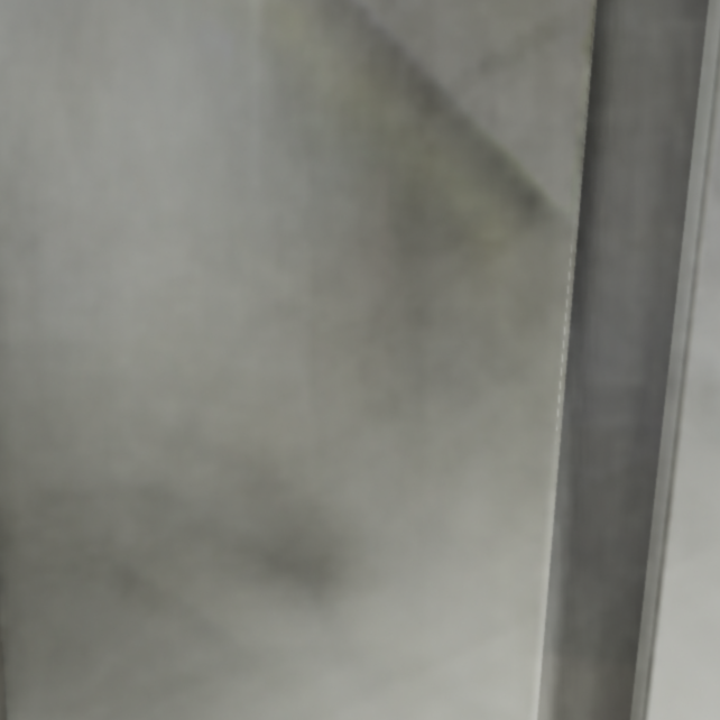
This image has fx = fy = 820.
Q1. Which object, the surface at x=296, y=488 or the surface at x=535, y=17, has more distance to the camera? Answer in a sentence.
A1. The surface at x=296, y=488 is farther.

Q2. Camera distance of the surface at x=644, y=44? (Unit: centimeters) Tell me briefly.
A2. 19.6 centimetres or so.

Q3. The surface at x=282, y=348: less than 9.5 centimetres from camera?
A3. Nope

